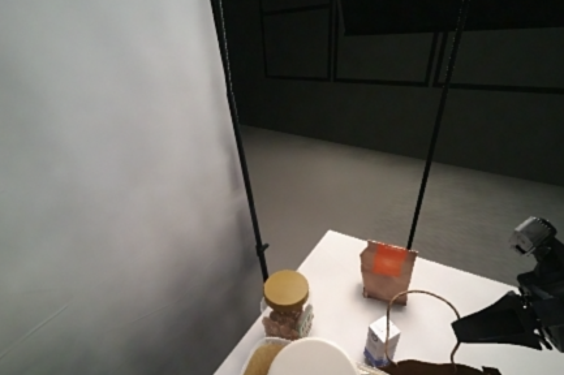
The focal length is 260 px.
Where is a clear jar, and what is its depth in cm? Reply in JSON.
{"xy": [279, 289], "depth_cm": 52.8}
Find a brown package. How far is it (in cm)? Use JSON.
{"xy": [379, 277], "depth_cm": 65.8}
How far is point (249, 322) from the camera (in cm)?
115.1
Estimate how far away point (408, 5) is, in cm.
108.2
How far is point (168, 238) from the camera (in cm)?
69.7
